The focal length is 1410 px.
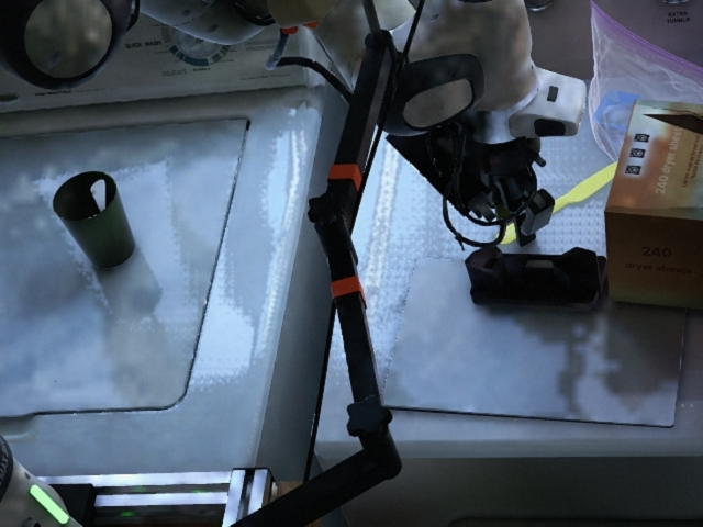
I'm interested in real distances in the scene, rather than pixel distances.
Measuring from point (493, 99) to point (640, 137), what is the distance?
6.93 inches

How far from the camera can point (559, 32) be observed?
1.673m

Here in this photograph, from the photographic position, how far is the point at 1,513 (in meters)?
1.308

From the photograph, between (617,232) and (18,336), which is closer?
(617,232)

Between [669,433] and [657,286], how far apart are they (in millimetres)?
157

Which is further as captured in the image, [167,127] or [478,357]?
[167,127]

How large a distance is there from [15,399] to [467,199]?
0.570 metres

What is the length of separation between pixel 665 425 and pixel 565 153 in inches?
15.35

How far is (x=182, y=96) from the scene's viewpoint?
5.996 ft

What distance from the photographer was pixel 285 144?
68.49 inches

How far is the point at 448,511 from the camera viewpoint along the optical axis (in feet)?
5.002

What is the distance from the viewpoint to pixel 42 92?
6.057 ft

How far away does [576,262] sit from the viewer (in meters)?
1.456

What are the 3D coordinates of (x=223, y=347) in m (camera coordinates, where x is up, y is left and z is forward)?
(-0.093, 0.141, 1.559)

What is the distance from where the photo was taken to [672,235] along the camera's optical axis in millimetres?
1376

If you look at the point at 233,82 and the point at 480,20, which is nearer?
the point at 480,20

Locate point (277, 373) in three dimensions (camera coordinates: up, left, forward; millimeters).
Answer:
(-122, 82, 1557)
